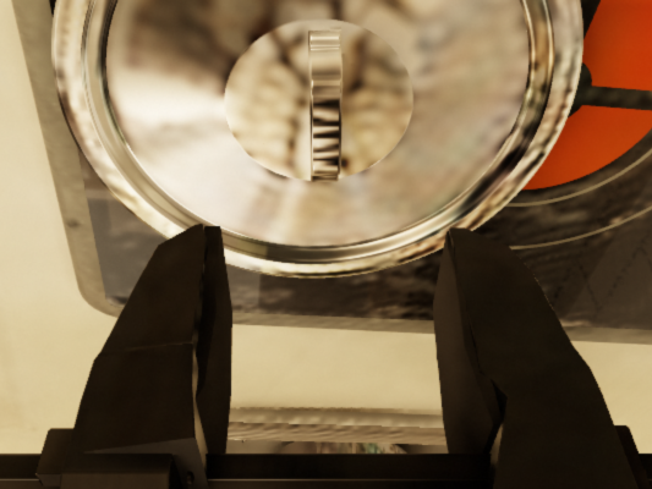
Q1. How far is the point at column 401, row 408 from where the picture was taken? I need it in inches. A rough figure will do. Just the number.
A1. 9

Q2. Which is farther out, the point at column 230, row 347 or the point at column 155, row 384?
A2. point at column 230, row 347

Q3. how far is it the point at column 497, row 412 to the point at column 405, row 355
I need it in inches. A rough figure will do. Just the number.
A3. 5

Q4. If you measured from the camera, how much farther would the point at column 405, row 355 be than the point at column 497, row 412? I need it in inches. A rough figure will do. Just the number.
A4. 4

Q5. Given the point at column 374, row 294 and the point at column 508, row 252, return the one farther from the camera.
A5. point at column 374, row 294

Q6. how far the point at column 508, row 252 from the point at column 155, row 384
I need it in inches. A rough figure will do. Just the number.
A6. 2

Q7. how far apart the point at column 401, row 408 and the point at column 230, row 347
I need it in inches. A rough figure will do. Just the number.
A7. 5

